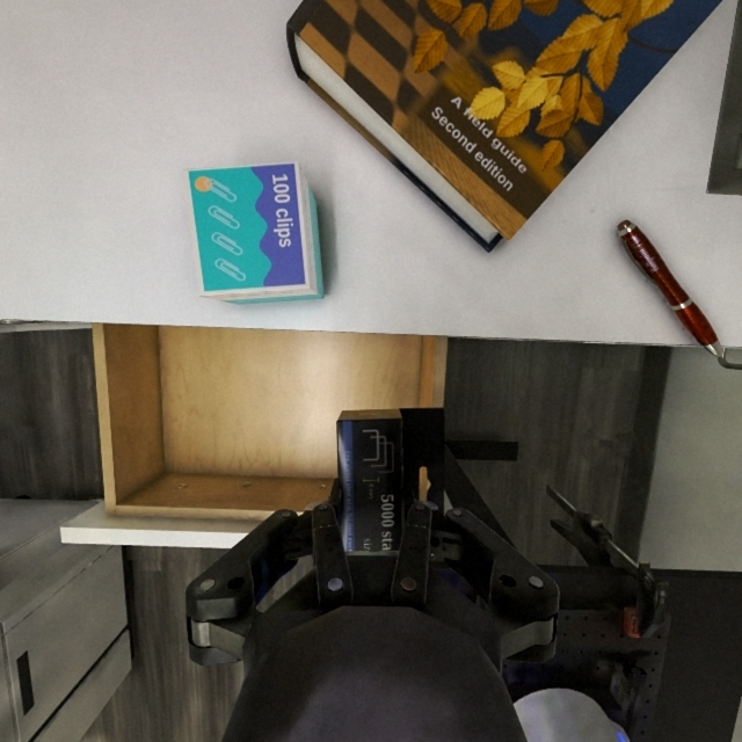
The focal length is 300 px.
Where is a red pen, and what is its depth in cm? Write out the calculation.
Location: (633, 241)
Edge pixels: (620, 223), (718, 356)
Apparent span = sqrt((718 - 620)**2 + (356 - 223)**2) = 165 px
Real span ~ 13.5 cm
Depth = focal length * real span / apparent span = 300 * 13.5 / 165 = 24.5 cm
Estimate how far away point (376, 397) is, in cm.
41.2
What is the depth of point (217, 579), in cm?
11.3
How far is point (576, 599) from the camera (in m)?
0.409
